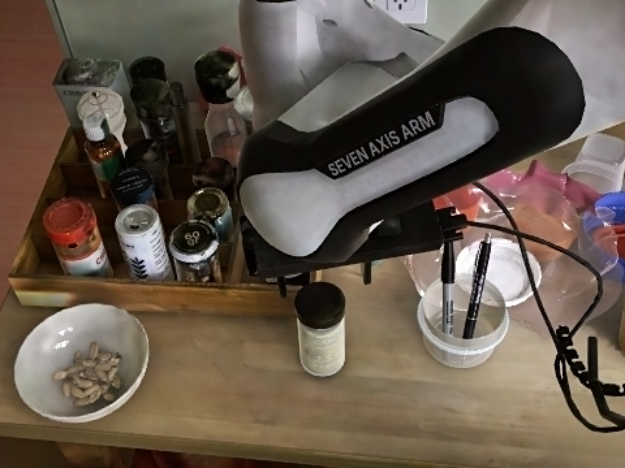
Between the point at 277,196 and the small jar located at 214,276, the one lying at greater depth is the small jar located at 214,276.
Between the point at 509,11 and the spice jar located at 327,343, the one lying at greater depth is the spice jar located at 327,343.
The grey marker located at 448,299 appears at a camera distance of 89.0 cm.
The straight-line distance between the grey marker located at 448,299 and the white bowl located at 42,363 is 45.1 cm.
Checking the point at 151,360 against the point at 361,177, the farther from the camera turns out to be the point at 151,360.
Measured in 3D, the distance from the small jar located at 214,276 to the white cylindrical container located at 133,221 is 11.2 cm.
